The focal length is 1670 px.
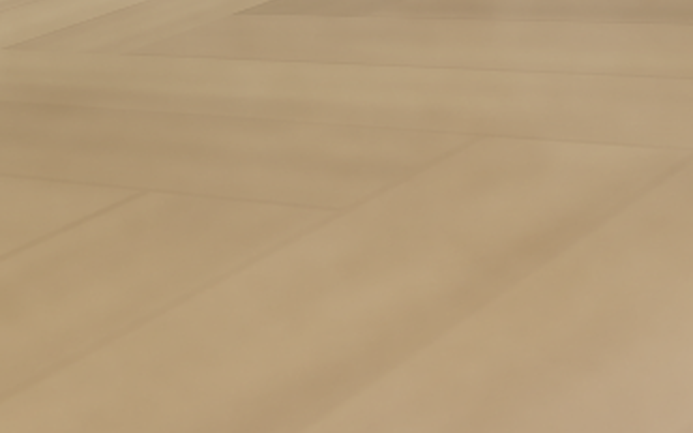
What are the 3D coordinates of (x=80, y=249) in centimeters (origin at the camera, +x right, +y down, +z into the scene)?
(-9.1, 1.1, 57.4)

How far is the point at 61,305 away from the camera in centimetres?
52.3

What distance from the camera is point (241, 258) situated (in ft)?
1.78

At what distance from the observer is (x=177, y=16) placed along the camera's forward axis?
3.155ft

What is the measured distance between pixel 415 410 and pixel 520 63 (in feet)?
1.18

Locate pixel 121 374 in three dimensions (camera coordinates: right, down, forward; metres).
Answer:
(-0.062, 0.044, 0.463)

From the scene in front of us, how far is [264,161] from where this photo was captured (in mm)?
649

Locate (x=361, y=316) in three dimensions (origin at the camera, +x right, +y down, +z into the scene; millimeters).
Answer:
(4, 29, 481)

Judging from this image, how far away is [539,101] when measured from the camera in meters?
0.68

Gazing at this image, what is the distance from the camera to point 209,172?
0.65m

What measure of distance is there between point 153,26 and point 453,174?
0.38 meters

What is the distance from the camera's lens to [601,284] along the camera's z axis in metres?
0.48

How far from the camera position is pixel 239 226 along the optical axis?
1.891ft

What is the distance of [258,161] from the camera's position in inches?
25.61
